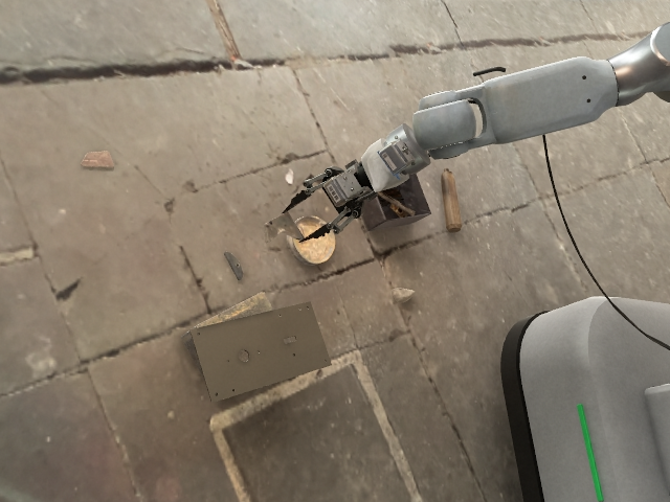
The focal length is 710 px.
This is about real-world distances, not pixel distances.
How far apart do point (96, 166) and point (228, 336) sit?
1.101 ft

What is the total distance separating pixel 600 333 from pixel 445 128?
517 mm

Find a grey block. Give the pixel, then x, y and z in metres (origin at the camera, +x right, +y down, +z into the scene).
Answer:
(260, 298), at (-0.117, 0.075, 1.110)

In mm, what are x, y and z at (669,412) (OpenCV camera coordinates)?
(573, 277, 1212)

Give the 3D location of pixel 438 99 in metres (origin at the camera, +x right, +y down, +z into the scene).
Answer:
(0.150, -0.220, 1.030)

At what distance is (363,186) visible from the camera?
1099 mm

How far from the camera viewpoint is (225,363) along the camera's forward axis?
103.4 cm

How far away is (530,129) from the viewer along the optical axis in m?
1.024

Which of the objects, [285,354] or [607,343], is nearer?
[285,354]

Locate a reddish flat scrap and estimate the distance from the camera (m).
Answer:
[87, 161], 1.088 m

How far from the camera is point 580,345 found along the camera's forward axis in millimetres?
1256

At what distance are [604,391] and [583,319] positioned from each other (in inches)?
5.46

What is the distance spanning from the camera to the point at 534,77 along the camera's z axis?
39.83 inches

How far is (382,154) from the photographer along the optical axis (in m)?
1.010

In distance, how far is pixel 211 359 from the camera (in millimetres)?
1024

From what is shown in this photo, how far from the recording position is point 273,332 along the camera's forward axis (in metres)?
1.100

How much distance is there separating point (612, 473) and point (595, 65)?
659 millimetres

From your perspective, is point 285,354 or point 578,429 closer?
point 285,354

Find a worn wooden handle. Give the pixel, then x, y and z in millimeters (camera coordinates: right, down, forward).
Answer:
(450,198), at (247, -113, 1512)

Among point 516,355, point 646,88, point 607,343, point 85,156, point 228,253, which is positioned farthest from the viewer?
point 516,355

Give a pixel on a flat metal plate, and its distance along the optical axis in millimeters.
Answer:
(305, 323), 1139 millimeters
